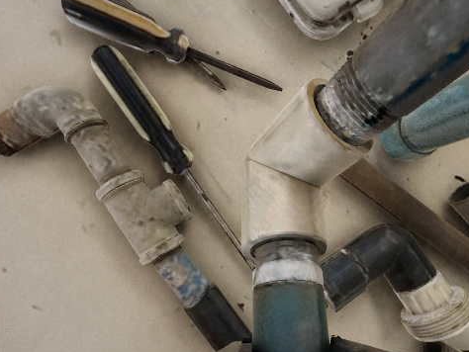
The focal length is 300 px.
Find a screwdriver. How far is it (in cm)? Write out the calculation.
Position in the image: (108, 62)
Edges: (164, 167), (188, 149)
Span in the image = √((188 - 164)² + (167 - 149)²) = 30 px
True span ≈ 2.0 cm
Depth = focal length × true span / span in the image = 300 × 2.0 / 30 = 20.0 cm
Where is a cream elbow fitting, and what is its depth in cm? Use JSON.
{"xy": [285, 145], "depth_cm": 8.8}
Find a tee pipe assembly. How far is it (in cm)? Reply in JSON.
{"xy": [128, 196], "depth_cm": 18.1}
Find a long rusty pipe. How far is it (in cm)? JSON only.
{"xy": [441, 236], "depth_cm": 23.3}
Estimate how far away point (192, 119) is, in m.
0.22
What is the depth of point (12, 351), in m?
0.20
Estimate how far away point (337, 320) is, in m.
0.24
